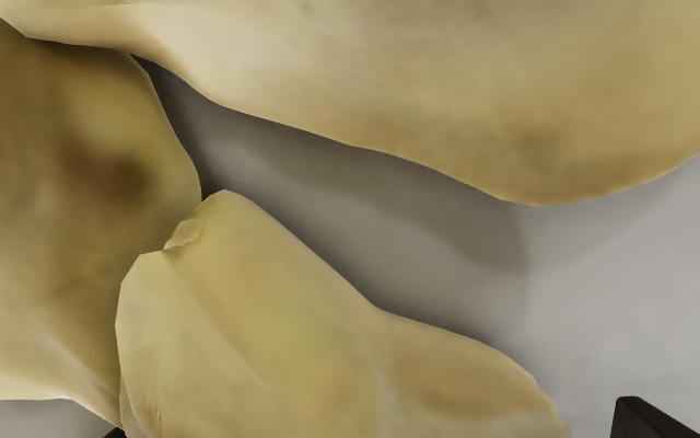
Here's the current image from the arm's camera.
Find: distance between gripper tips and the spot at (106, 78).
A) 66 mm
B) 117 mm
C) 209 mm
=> A
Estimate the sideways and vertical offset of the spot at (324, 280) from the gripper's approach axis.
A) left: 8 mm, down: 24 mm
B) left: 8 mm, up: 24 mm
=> B
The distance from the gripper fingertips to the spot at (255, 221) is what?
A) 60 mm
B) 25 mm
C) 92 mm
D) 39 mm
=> D
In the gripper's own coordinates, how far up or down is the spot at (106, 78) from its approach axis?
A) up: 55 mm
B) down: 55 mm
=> A
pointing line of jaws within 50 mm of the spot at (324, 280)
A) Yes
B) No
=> A
